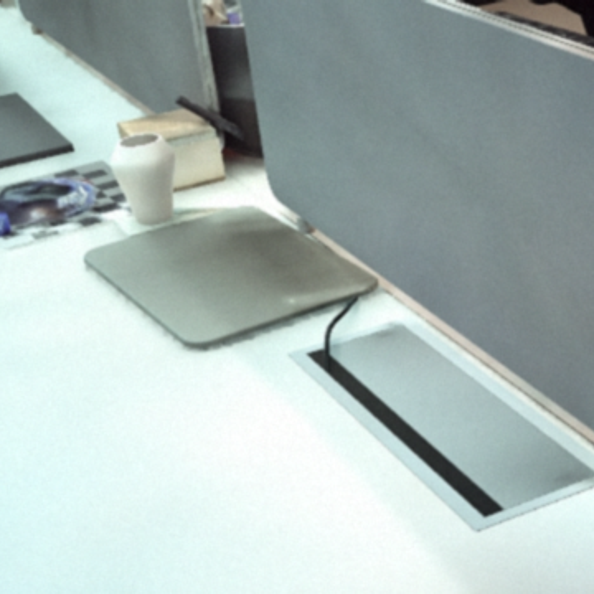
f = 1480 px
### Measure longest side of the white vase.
0.1 m

